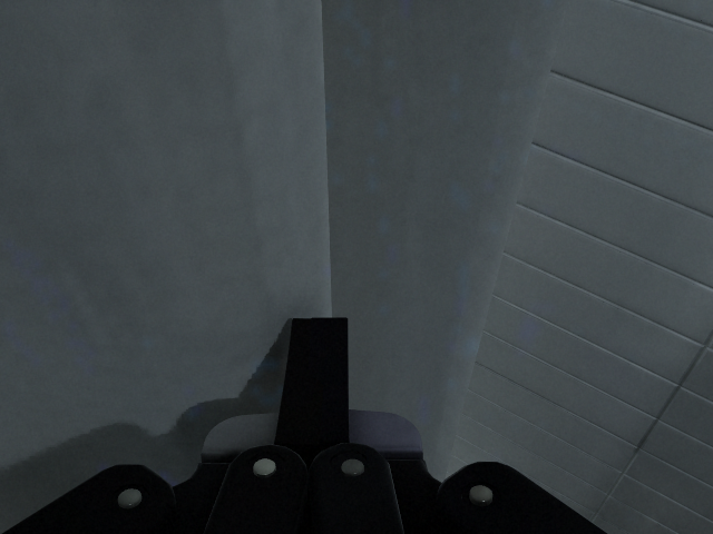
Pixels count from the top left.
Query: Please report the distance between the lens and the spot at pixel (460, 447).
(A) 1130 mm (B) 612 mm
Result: A
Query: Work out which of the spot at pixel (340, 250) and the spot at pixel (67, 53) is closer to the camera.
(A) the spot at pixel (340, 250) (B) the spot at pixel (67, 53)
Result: B
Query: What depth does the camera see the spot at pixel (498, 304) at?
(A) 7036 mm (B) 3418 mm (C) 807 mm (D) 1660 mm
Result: C
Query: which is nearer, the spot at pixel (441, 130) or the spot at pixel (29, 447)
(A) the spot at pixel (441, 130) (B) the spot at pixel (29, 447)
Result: B
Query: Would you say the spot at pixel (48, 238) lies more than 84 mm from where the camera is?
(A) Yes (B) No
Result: A
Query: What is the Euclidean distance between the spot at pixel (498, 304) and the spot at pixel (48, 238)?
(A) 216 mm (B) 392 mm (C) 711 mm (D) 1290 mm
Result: C
